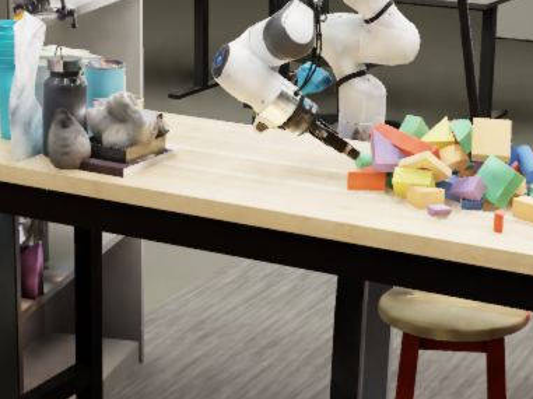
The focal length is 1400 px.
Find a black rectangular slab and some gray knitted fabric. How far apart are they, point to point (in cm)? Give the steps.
Black rectangular slab: pixel (98, 150), depth ≈ 283.0 cm
Gray knitted fabric: pixel (119, 128), depth ≈ 286.6 cm
Difference in the image plane ≈ 5.9 cm
Depth difference = 286.6 - 283.0 = 3.6 cm
Total distance = √(difference in the image plane² + depth difference²) = √(5.9² + 3.6²) = 6.9 cm
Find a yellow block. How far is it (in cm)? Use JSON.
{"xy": [400, 179], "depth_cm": 267.6}
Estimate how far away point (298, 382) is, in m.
4.259
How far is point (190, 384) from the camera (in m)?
4.229
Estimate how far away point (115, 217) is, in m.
2.774
